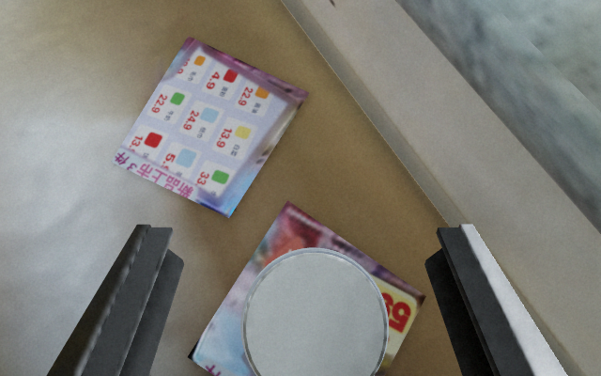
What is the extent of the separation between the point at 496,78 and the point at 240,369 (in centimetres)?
23.9

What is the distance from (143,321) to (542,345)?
0.108m

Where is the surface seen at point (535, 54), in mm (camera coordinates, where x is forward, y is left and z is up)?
(133, -91, 51)

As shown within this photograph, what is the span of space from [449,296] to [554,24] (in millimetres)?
116

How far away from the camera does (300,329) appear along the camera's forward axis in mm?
138

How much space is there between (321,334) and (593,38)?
0.157m

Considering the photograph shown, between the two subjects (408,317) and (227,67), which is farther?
(227,67)

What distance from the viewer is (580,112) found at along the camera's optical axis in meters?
0.125

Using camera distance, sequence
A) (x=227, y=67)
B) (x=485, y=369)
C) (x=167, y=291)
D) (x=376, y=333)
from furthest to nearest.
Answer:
(x=227, y=67), (x=376, y=333), (x=167, y=291), (x=485, y=369)

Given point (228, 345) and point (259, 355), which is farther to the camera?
point (228, 345)

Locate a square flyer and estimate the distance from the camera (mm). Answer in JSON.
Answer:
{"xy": [210, 107], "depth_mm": 317}

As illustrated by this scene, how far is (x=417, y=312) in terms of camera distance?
255 mm

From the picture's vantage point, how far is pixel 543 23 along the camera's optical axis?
137 mm

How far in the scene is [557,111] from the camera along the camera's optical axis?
130mm

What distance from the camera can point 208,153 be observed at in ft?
0.991

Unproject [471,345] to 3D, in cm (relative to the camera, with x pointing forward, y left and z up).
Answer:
(9.9, -4.9, -4.5)

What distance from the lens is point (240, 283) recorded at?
0.266 m

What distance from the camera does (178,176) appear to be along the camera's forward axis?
0.296 metres
